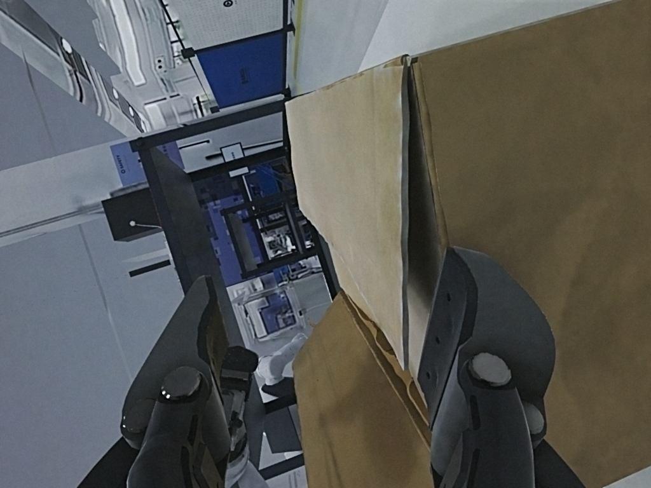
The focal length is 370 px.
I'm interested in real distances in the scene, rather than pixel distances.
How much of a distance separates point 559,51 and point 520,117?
22 millimetres

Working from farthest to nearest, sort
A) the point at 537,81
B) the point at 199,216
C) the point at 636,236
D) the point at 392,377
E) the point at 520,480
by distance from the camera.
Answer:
the point at 199,216
the point at 392,377
the point at 636,236
the point at 537,81
the point at 520,480

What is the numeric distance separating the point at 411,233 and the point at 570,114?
7.3cm

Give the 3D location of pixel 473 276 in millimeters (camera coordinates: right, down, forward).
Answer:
(36, 8, 88)

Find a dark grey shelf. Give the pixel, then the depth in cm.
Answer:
(180, 215), 90.5 cm

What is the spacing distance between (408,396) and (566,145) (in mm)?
226

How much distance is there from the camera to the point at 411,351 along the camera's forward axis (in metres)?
0.27

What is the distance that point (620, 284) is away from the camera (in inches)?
6.04

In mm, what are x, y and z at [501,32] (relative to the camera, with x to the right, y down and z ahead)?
(54, -65, 112)

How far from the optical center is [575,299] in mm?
150

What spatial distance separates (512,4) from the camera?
265mm

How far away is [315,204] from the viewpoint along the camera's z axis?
0.32 metres

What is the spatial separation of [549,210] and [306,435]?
0.32 metres

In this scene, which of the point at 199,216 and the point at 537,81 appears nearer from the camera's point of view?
the point at 537,81

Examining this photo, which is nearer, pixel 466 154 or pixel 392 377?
pixel 466 154

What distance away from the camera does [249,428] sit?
2.960 feet

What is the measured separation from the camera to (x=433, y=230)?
5.28 inches

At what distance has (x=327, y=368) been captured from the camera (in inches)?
15.69
